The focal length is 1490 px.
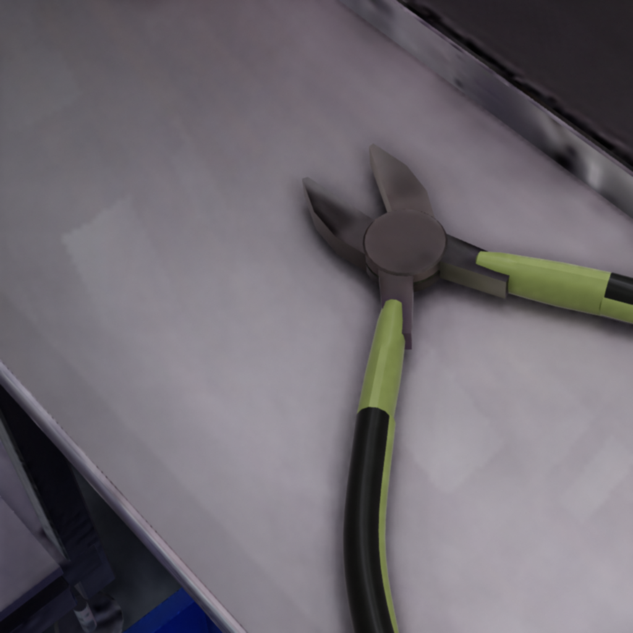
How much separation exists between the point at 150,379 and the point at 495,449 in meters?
0.085

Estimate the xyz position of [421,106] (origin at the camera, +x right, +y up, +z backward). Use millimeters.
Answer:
(29, 58, -409)

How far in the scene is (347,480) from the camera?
34.3 cm

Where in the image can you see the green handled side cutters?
(403, 243)

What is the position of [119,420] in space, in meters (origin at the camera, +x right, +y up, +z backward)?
(-0.047, -0.025, -0.357)

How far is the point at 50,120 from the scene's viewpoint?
0.417m

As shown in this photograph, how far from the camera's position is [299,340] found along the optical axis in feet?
1.205

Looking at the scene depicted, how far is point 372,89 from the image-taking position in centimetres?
41.4

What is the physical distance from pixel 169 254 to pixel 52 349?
40 mm

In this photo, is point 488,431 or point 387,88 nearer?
point 488,431

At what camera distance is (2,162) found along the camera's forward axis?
0.409 meters

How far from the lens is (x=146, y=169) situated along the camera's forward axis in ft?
1.324

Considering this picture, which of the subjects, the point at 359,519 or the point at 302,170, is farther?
the point at 302,170

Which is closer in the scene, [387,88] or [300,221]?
[300,221]

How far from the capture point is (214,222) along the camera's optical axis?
0.391 meters

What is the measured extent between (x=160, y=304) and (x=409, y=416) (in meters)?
0.071

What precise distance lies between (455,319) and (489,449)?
3.8cm

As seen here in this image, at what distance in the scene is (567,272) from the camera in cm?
35.6
